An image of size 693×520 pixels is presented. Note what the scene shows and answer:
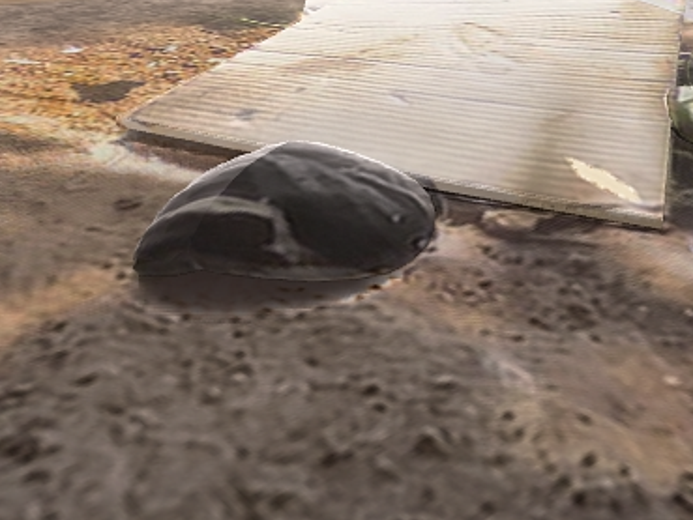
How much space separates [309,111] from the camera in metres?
0.480

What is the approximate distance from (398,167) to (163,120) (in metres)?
0.140

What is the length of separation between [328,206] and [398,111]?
0.202 m

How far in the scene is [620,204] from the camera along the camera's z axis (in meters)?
0.354

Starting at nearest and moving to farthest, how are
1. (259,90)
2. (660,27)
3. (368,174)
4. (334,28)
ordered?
(368,174) → (259,90) → (660,27) → (334,28)

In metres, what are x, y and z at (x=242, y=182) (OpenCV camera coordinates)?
(-0.038, -0.028, 0.302)

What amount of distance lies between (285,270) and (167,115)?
21.9 cm

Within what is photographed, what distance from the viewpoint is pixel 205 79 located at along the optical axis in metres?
0.554

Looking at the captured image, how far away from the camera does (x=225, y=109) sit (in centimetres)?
47.7

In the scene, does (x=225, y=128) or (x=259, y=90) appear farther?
(x=259, y=90)

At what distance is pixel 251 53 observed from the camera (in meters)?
0.645

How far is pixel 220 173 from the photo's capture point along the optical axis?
318 mm

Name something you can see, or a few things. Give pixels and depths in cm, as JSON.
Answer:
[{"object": "beige ribbed cardboard sheet", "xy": [478, 118], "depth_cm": 47.7}]

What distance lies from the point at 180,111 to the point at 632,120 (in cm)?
25.6

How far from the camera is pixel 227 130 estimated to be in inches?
17.31

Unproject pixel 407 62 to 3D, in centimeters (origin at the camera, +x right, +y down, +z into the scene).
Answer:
(4.5, -14.5, 61.3)

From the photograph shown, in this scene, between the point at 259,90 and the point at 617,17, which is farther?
the point at 617,17

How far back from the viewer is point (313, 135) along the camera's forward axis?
1.431 ft
